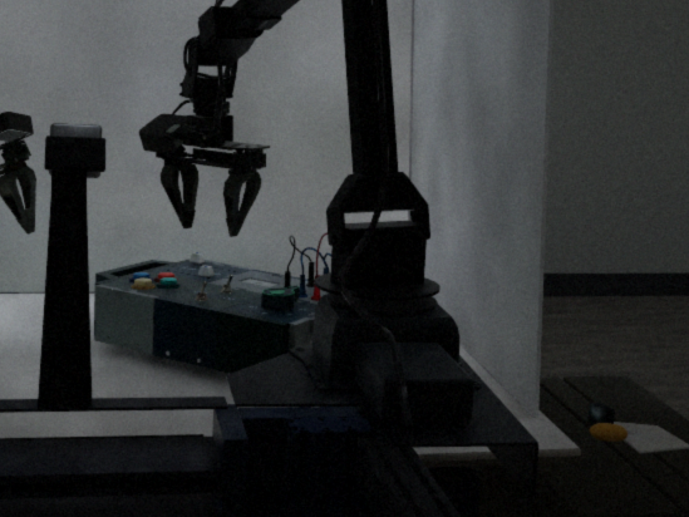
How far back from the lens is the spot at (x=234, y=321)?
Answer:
1505 mm
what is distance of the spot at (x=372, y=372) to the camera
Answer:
1077 mm
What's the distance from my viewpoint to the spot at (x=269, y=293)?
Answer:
1534 mm
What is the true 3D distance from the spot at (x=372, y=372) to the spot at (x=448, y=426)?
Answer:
82 mm
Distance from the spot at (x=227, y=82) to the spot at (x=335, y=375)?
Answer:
522 mm
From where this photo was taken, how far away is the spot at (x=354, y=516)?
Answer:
1052 mm
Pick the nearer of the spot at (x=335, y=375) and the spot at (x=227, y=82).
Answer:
the spot at (x=335, y=375)
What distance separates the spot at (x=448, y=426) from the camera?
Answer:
1051 mm
